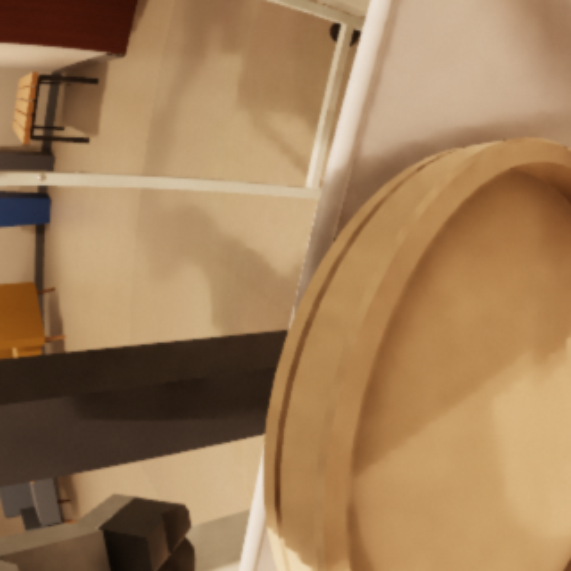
Q1. When you look at this photo, can you tell me which of the two, the round wooden lid at pixel 498,323 or pixel 364,548, is positioned farther away from the camera that took it?
[A] the round wooden lid at pixel 498,323
[B] pixel 364,548
A1. A

Q2. When you look at this photo, can you tell me which of the two, pixel 222,250 or pixel 388,359, is positioned farther away from the camera that took it?
[A] pixel 222,250
[B] pixel 388,359
A2. A

Q3. When you look at this photo, can you tell me which of the two, pixel 327,116 or pixel 279,100, is positioned farther away from the camera that took it?
[A] pixel 279,100
[B] pixel 327,116
A3. A

